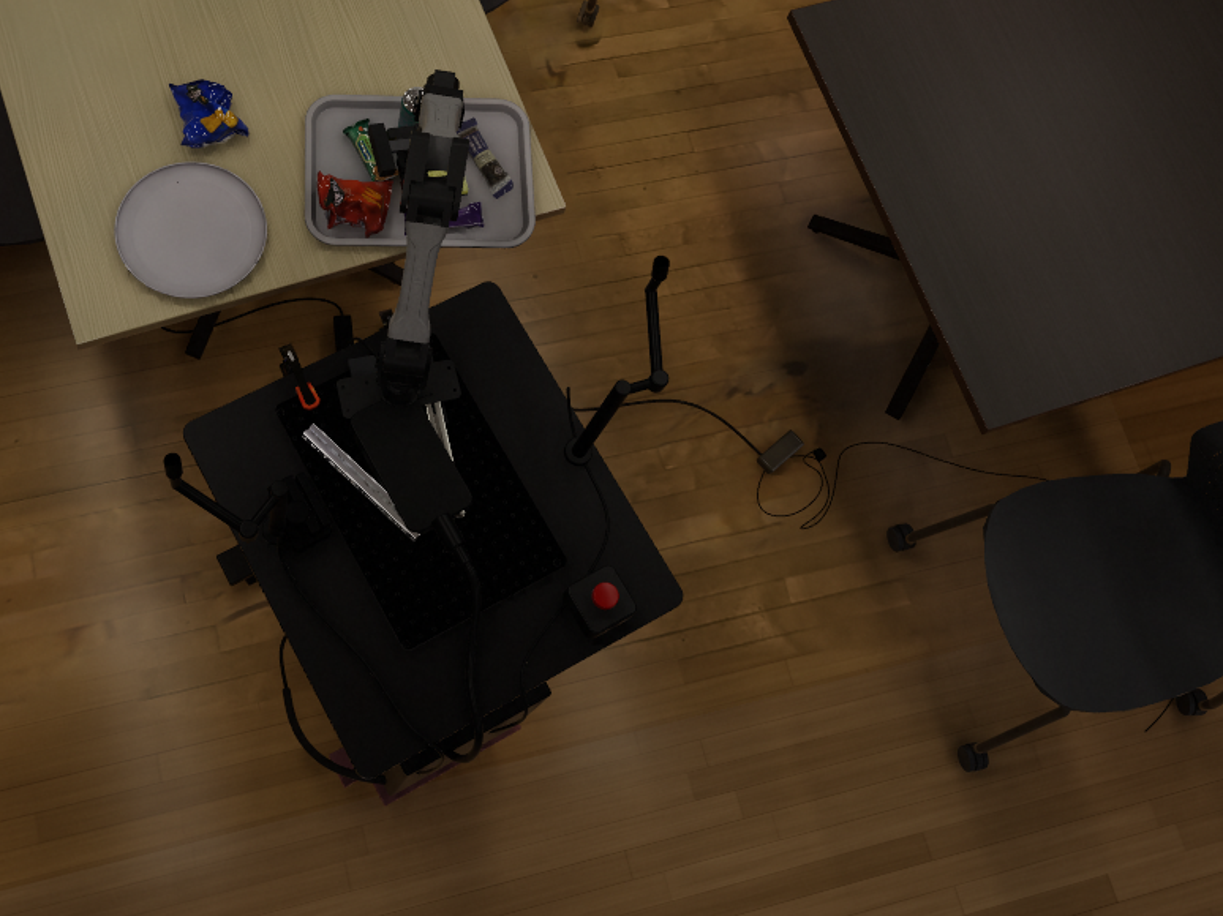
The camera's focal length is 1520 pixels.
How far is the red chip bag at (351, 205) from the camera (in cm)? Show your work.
True span ~ 12.3 cm
Opposite edges: (319, 201), (387, 210)
Span in the image = sqrt((387 - 319)**2 + (210 - 201)**2) = 69 px
Distance from the camera = focal length * true span / span in the image = 1520 * 12.3 / 69 = 271.0 cm
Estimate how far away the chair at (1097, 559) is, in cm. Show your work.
True span ~ 45.1 cm
Opposite edges: (1071, 476), (1144, 705)
Span in the image = sqrt((1144 - 1071)**2 + (705 - 476)**2) = 240 px
Distance from the camera = focal length * true span / span in the image = 1520 * 45.1 / 240 = 285.6 cm
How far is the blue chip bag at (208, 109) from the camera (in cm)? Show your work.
True span ~ 12.2 cm
Opposite edges: (203, 79), (215, 143)
Span in the image = sqrt((215 - 203)**2 + (143 - 79)**2) = 65 px
Distance from the camera = focal length * true span / span in the image = 1520 * 12.2 / 65 = 285.3 cm
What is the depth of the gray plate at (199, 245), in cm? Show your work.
True span ~ 26.6 cm
Opposite edges: (114, 230), (266, 230)
Span in the image = 266 - 114 = 152 px
Distance from the camera = focal length * true span / span in the image = 1520 * 26.6 / 152 = 266.0 cm
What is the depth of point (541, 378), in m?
2.595
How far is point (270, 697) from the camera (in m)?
3.123
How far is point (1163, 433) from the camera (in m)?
3.567
